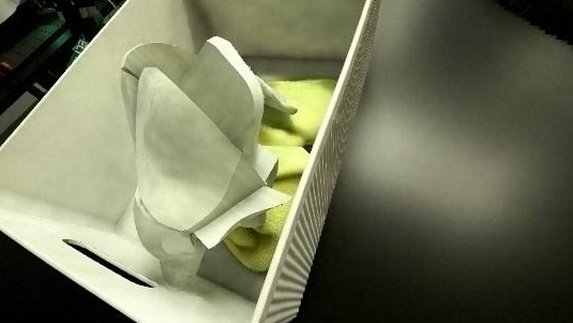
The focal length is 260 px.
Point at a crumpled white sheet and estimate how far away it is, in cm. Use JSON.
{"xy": [184, 188], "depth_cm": 17.5}
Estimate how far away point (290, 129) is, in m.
0.31
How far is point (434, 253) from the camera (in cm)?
24.4
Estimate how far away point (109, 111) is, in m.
0.32
